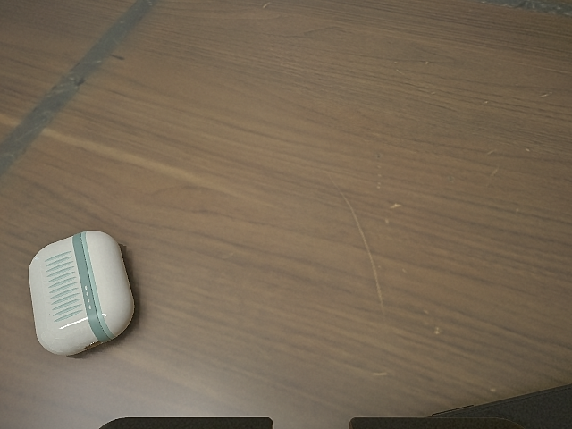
[INFO] dist pixel (539, 35) to the white earbud case located at (70, 297) (cm): 36.5
[INFO] estimated depth of the white earbud case located at (70, 297) (cm): 19.5
[INFO] more remote of pixel (539, 35) and pixel (234, 313): pixel (539, 35)
[INFO] pixel (420, 348) vs pixel (63, 236) closest: pixel (420, 348)
[INFO] pixel (185, 335) depth from viewpoint (cm): 20.6
[INFO] distance from camera to pixel (53, 47) (cm): 32.6
[INFO] pixel (172, 259) observed depth (cm): 22.8
